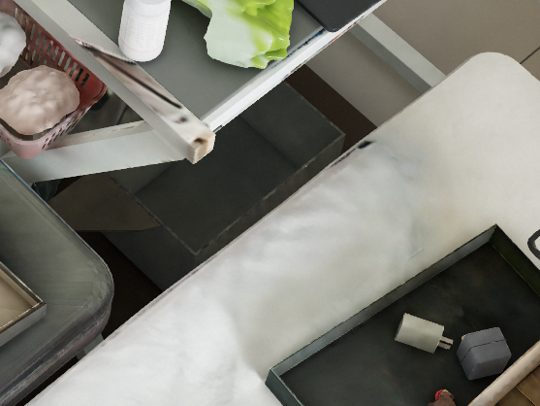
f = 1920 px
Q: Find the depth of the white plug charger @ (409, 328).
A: About 2.06 meters.
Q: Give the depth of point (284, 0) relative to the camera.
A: About 1.99 meters.
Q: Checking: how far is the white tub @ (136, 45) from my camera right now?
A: About 1.95 meters.
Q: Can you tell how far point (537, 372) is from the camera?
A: About 2.09 meters.
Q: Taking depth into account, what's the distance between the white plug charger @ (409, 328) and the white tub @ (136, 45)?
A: About 0.43 meters.
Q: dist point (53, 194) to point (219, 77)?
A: About 0.60 meters.
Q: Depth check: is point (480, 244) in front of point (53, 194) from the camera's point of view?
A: Yep.
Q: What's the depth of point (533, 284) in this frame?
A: About 2.15 meters.
